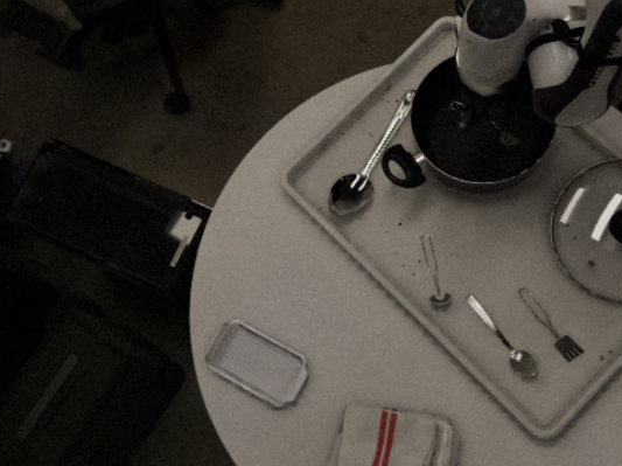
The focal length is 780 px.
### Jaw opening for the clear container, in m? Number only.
0.08

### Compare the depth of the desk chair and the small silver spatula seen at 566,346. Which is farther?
desk chair

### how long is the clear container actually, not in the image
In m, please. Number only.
0.15

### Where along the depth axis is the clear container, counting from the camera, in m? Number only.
1.26

